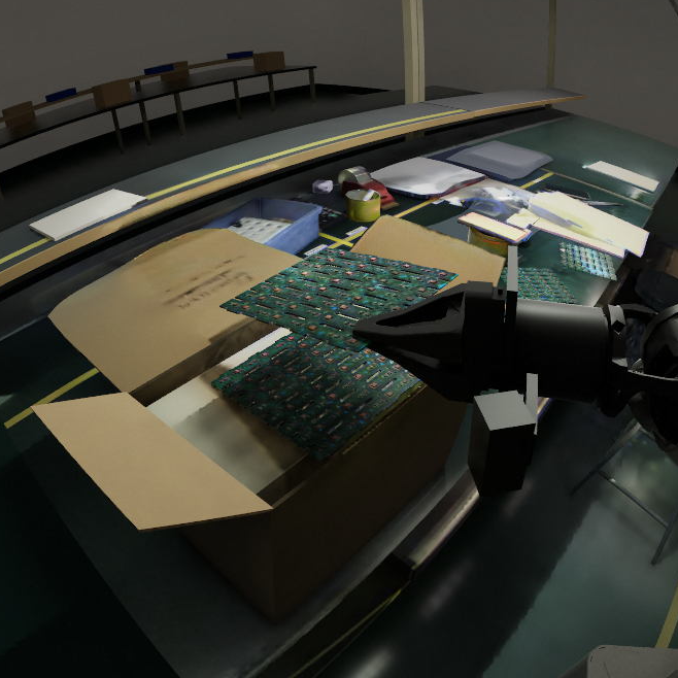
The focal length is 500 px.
Of the point at (x=587, y=611) and the point at (x=258, y=364), the one with the larger depth is the point at (x=587, y=611).
Comparing the point at (x=32, y=539) with the open cardboard box @ (x=293, y=548), the object at greater depth is the point at (x=32, y=539).
The point at (x=250, y=361) has a depth from the camera of 45cm.
Of the two, the point at (x=77, y=458) and the green circuit board panel @ (x=334, y=279), the one nearest the camera is the point at (x=77, y=458).
The point at (x=255, y=621) has a depth from the camera of 42cm.
